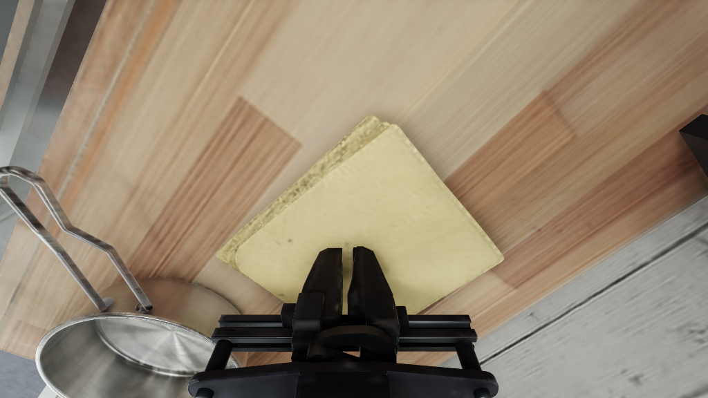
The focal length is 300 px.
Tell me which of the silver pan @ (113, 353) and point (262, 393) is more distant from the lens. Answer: It would be the silver pan @ (113, 353).
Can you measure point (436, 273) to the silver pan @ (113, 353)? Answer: Around 205 millimetres.
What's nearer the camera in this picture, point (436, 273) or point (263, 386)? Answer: Closer: point (263, 386)
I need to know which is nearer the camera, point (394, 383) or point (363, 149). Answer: Closer: point (394, 383)
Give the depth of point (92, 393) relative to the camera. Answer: Looks like 171 millimetres.
